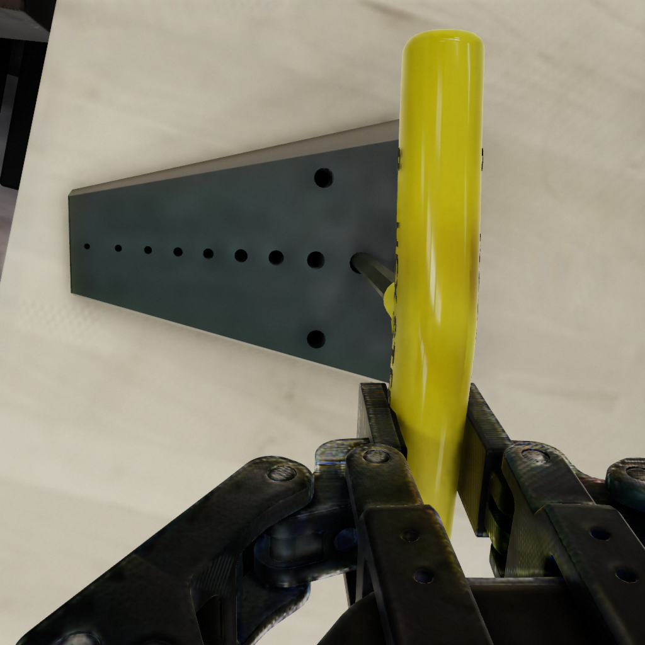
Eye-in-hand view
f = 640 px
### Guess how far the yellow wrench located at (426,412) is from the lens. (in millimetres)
Estimated at 142 millimetres.

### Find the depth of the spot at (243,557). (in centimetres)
The spot at (243,557) sits about 12.3 centimetres away.

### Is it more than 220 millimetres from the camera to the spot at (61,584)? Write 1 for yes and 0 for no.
1

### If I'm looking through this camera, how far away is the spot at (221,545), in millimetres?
Maybe 98 millimetres.

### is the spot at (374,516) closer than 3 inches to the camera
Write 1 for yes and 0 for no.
0

